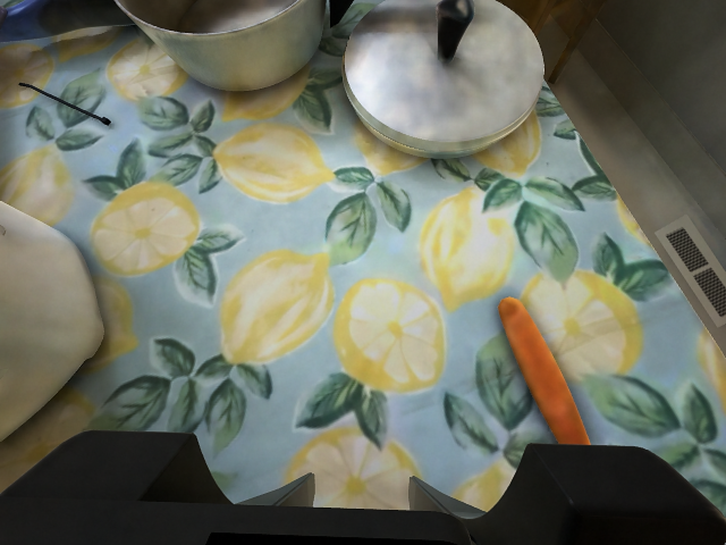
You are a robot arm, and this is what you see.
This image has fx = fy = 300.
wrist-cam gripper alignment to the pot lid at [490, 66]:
right: 92mm, then up: 219mm
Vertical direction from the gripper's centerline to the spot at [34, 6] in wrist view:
up
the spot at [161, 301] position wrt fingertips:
left: 139mm, then up: 57mm, then forward: 81mm
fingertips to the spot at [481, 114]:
237mm
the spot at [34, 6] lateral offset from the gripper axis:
left: 267mm
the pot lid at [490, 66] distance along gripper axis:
149mm
